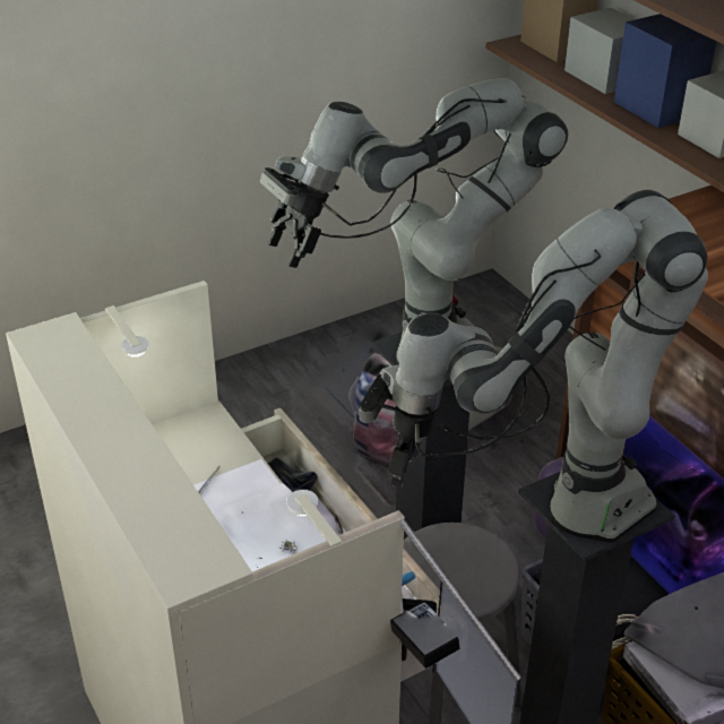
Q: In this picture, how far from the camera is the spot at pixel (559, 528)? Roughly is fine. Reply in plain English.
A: The spot at pixel (559, 528) has a depth from the camera of 8 feet.
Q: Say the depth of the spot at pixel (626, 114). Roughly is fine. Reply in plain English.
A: The camera's distance to the spot at pixel (626, 114) comes out to 11 feet.
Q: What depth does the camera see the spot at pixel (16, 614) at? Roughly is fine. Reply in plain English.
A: Along the camera's viewing axis, the spot at pixel (16, 614) is 11 feet out.
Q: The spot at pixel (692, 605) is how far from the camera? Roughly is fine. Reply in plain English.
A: The spot at pixel (692, 605) has a depth from the camera of 9 feet.
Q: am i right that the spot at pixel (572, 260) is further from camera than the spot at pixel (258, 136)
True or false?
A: False.
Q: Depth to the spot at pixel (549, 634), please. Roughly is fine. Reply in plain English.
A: The spot at pixel (549, 634) sits 9 feet from the camera.
